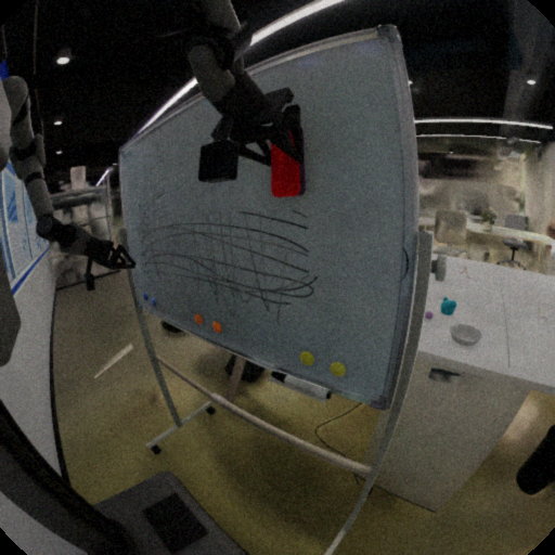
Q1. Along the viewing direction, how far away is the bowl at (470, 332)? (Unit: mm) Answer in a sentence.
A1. From the viewpoint of this photo, the bowl at (470, 332) is 575 millimeters away.

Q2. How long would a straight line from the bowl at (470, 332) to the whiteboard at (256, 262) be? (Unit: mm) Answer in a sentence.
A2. In the real scene, the bowl at (470, 332) and the whiteboard at (256, 262) are separated by 624 millimeters, point to point.

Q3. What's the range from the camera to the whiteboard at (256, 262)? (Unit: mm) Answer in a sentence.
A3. Along the camera's viewing axis, the whiteboard at (256, 262) is 456 millimeters out.

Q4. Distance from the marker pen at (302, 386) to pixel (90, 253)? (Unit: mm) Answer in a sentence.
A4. The actual distance between pixel (90, 253) and the marker pen at (302, 386) is close to 589 millimeters.

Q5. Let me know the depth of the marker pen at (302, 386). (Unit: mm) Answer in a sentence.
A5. The marker pen at (302, 386) has a depth from the camera of 441 millimeters.

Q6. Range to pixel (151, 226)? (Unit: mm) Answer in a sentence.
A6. Pixel (151, 226) appears at a camera distance of 659 millimeters.

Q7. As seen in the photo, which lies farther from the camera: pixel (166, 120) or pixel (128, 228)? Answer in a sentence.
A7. Seen from the camera, of pixel (166, 120) and pixel (128, 228) the further one is pixel (128, 228).

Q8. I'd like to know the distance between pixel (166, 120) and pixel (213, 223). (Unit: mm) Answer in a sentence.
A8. The distance from pixel (166, 120) to pixel (213, 223) is 315 millimeters.

